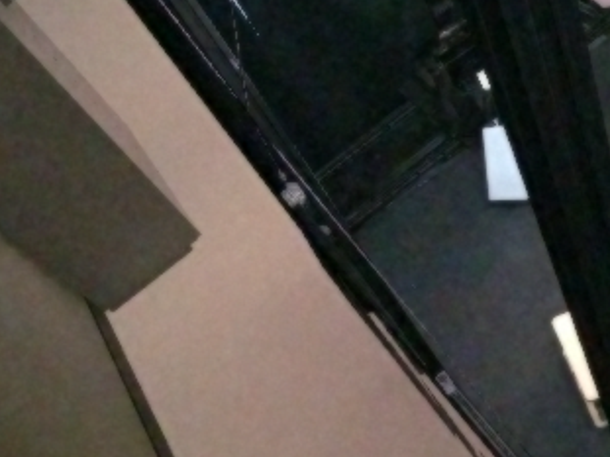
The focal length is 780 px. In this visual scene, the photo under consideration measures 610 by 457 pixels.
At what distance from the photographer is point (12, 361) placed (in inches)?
77.01

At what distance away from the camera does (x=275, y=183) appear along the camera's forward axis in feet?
5.463

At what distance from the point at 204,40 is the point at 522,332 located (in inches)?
30.33

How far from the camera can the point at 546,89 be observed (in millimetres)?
193

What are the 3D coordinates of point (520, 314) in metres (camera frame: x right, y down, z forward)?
(0.369, 0.146, 1.299)

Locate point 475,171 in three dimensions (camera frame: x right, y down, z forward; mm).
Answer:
(339, -112, 1540)

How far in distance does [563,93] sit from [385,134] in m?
1.533

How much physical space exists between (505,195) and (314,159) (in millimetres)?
464

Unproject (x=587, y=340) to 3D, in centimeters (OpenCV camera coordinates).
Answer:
(10.8, 4.2, 28.7)

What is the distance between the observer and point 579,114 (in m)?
0.203

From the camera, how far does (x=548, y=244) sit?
0.251m

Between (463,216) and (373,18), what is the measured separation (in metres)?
0.459

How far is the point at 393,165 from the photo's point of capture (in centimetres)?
165.5

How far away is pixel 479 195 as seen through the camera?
150.0 cm

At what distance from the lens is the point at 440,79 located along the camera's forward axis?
1.590 metres

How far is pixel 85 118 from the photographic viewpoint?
250.0cm

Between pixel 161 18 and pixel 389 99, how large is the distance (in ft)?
1.947
